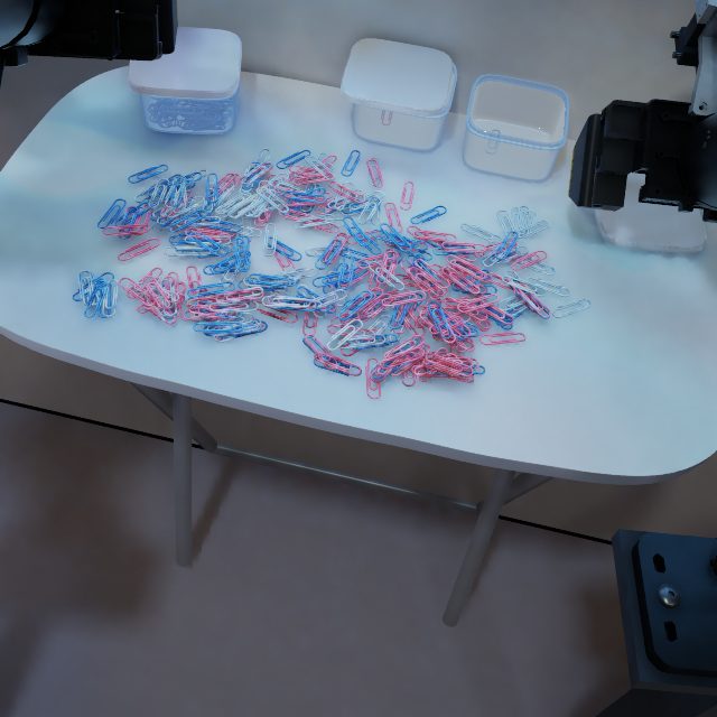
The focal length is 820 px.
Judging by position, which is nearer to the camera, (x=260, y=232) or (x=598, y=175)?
(x=598, y=175)

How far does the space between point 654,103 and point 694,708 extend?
377 mm

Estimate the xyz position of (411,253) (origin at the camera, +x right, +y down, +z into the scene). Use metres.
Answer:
(0.037, -0.073, 0.570)

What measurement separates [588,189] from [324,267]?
180 mm

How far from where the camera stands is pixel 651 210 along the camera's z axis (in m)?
0.612

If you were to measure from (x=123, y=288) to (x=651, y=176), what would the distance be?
33.5 cm

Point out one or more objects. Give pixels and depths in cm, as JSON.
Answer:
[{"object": "white plastic lid", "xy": [399, 90], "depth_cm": 60.7}, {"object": "clear container", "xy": [537, 134], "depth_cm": 66.0}]

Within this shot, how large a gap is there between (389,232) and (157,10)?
209 millimetres

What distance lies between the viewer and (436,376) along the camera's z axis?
50.4cm

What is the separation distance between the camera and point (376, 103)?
1.960ft

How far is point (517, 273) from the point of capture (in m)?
0.558

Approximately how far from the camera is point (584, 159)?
535mm

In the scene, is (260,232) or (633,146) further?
(260,232)

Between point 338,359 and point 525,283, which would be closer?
point 338,359

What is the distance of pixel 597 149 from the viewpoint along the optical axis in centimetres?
52.4

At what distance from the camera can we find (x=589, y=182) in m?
0.532

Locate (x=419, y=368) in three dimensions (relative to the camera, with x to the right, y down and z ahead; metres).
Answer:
(0.038, 0.006, 0.511)

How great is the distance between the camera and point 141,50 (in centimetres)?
44.6
